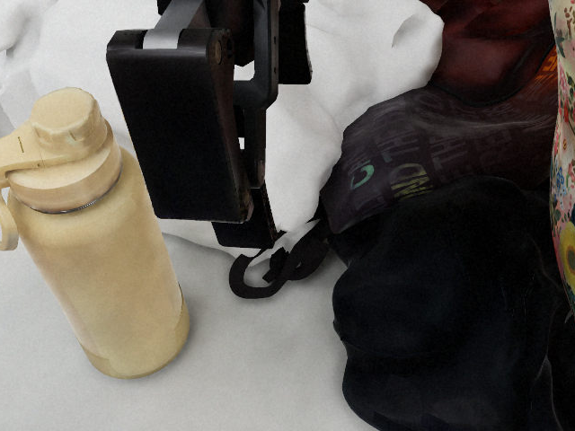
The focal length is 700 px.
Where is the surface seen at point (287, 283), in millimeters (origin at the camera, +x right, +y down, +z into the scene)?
(0, 62, 636)

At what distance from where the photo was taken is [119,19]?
558mm

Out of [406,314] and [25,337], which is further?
[25,337]

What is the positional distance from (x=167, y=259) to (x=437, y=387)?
222 mm

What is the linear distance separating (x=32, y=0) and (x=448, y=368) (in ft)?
1.492

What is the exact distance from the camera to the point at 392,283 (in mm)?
531

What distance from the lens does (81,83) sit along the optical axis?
1.812 ft

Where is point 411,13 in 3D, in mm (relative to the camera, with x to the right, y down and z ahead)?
(113, -184, 635)

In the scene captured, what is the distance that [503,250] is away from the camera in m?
0.552

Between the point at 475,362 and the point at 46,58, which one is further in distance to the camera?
the point at 46,58

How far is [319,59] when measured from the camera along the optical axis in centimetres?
61.6

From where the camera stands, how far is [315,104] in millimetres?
614

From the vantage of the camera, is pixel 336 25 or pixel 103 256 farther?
pixel 336 25

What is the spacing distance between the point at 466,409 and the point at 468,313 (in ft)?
0.231

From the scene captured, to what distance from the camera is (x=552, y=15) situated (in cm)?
42.7

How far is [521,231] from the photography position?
56.3cm

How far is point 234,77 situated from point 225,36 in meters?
0.389
